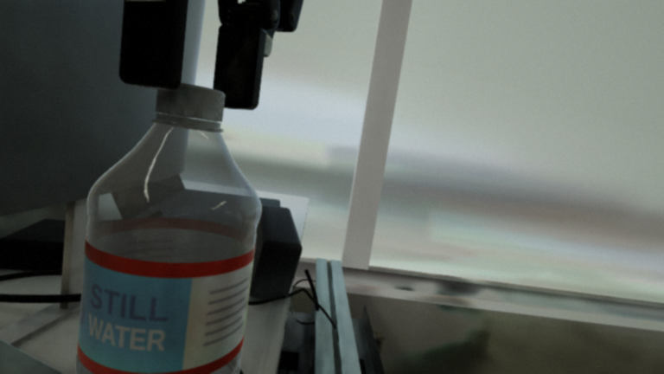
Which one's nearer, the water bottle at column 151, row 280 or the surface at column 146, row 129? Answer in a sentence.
Of the surface at column 146, row 129 and the water bottle at column 151, row 280, the one nearer the lens is the water bottle at column 151, row 280.
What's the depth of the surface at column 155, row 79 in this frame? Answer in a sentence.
The surface at column 155, row 79 has a depth from the camera of 12.8 cm.
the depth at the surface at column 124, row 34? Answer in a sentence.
The surface at column 124, row 34 has a depth from the camera of 13.1 cm.
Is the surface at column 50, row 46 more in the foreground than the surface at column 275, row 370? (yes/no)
Yes.
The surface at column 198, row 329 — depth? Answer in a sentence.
The picture puts the surface at column 198, row 329 at a depth of 14.0 cm.
